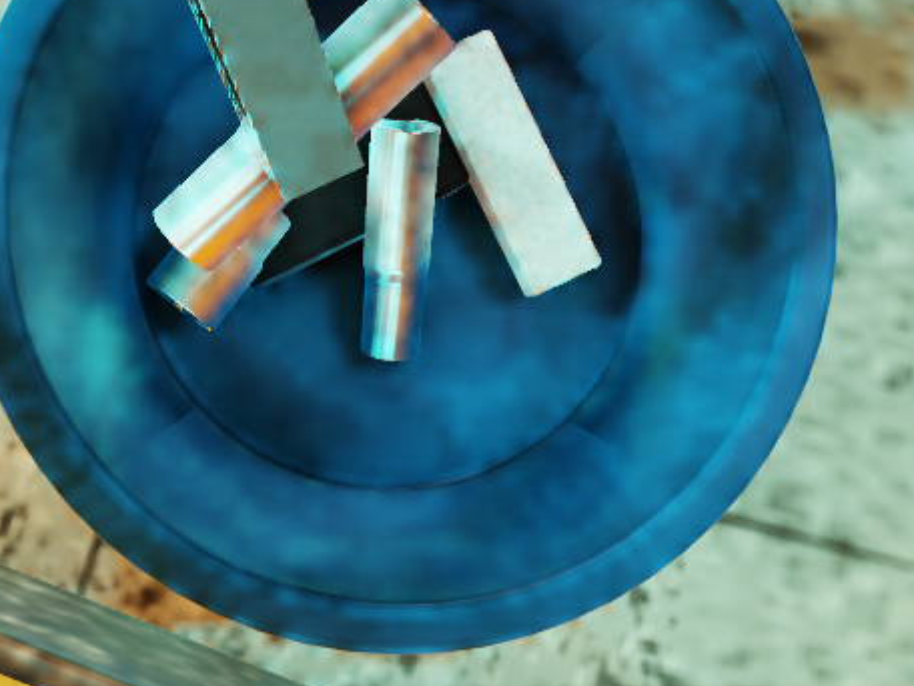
Measured in 3D, the distance from the deep socket at (407,179) to the rectangular block at (530,229) is 0.049 m.
A grasp on the deep socket at (407,179) requires a jaw opening of about 0.021 m.
At its longest, the deep socket at (407,179) measures roughly 0.080 m.
